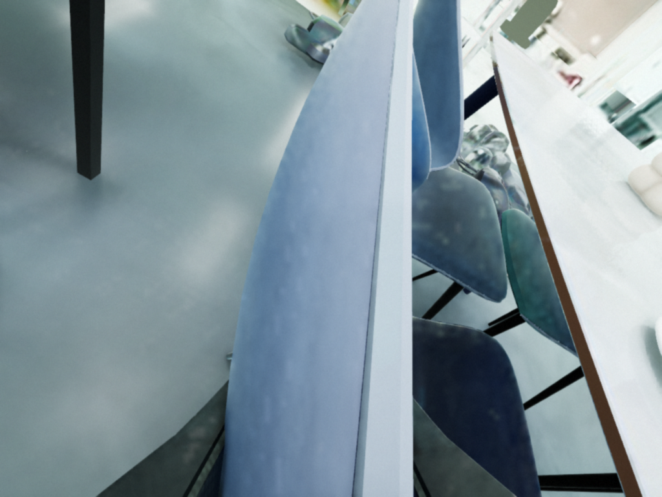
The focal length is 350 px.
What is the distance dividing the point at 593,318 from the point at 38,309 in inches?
35.44

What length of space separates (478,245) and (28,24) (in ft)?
4.809

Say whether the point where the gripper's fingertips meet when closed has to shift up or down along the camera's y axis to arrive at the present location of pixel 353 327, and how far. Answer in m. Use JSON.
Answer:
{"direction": "up", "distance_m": 0.026}

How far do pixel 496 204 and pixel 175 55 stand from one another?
1579 mm

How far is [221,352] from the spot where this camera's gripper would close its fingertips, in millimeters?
813

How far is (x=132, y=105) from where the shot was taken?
111.4 cm

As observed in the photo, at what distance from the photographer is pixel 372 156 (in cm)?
6.4

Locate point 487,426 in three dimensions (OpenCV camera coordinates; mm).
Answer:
(216, 247, 487)

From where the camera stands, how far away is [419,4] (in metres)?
0.544

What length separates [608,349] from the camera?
0.803 feet

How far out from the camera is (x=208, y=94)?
1.328m

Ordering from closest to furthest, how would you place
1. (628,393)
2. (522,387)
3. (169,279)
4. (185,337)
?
1. (628,393)
2. (185,337)
3. (169,279)
4. (522,387)

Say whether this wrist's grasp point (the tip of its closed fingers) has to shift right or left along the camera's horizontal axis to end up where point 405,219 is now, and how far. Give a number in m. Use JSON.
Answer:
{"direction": "right", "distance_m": 0.016}

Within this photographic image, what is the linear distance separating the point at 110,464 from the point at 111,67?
1.163m

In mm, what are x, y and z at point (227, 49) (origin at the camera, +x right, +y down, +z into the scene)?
(-459, -885, 1564)

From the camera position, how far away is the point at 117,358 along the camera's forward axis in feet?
2.383

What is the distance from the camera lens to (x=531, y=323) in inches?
30.16

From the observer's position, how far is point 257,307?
0.061 metres

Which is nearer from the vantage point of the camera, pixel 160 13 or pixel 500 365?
pixel 500 365

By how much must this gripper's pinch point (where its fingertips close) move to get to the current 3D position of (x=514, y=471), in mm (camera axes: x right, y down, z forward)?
(250, 261, 373)

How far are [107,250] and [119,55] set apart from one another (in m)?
0.790

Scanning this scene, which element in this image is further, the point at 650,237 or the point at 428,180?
the point at 428,180

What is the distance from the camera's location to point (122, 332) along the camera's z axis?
2.478ft

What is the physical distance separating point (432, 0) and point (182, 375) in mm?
824

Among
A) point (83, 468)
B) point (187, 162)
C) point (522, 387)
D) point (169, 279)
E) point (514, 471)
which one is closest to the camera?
point (514, 471)

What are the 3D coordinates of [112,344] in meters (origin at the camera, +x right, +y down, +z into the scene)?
(-0.457, 0.201, 0.734)

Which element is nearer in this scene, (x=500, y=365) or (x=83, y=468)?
(x=500, y=365)
